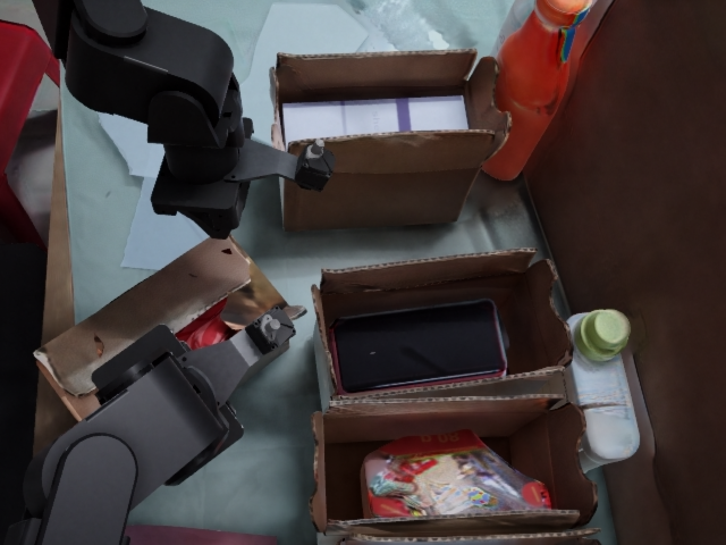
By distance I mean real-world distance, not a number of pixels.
* **direct distance the spot at (197, 371)–the spot at (661, 120):** 44cm.
* **the spot at (498, 270) camera distance:** 81cm.
* **the spot at (368, 470) compared to the spot at (197, 371), nearer:** The spot at (197, 371).
* **the spot at (472, 217) distance from viewpoint:** 100cm.
* **estimated depth of the spot at (70, 320):** 92cm.
